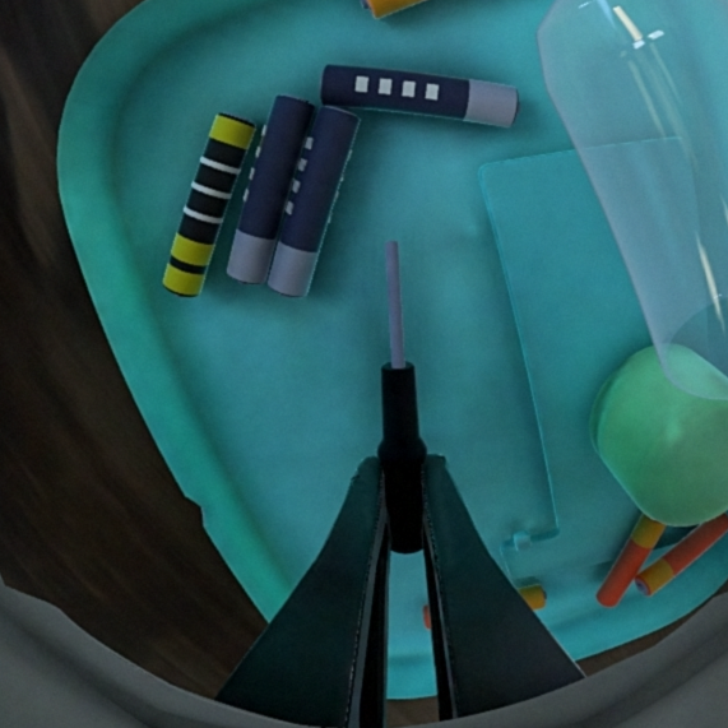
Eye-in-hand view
Need depth of the black small screwdriver at [406, 476] from the camera. In meters, please. No need to be exact. around 0.10 m
If I'm looking through this camera, how far away is the navy blue batteries at [318, 188], in meters? No need to be exact. around 0.10 m
how about the navy blue battery at [249, 269], is it farther than 0.25 m from the camera nope
What's the depth of the green rounded cylinder at [680, 441] in this frame, in meters? No need to be exact. around 0.09 m
closer one? the spot at pixel [332, 344] / the black yellow battery at [218, 154] the black yellow battery at [218, 154]
